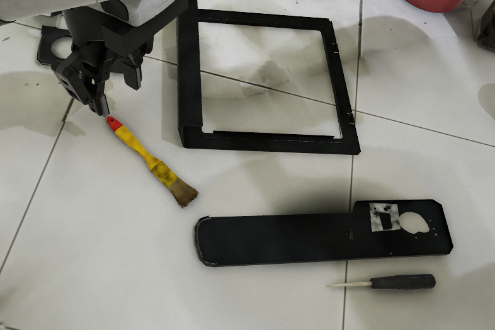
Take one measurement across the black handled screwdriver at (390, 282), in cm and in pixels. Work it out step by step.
Actual size ≈ 13.4 cm
Edges: (329, 285), (435, 280)
Apparent size = √((435 - 329)² + (285 - 280)²) = 106 px
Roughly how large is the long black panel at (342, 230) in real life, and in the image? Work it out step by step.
Actual size ≈ 34.4 cm
Edges: (194, 238), (447, 225)
Apparent size = √((447 - 194)² + (238 - 225)²) = 253 px
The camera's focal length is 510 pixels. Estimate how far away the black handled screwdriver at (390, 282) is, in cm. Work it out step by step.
Depth = focal length × actual size / apparent size = 510 × 13.4 / 106 = 64.5 cm
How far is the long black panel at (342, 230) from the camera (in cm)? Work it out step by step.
Depth = focal length × actual size / apparent size = 510 × 34.4 / 253 = 69.3 cm
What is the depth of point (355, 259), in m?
0.65
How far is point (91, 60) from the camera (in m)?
0.53
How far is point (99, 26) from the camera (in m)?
0.49
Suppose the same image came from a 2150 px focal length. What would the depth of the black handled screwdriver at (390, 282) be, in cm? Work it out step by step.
Depth = focal length × actual size / apparent size = 2150 × 13.4 / 106 = 271.8 cm
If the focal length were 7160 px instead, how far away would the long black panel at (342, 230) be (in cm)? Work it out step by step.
Depth = focal length × actual size / apparent size = 7160 × 34.4 / 253 = 973.5 cm
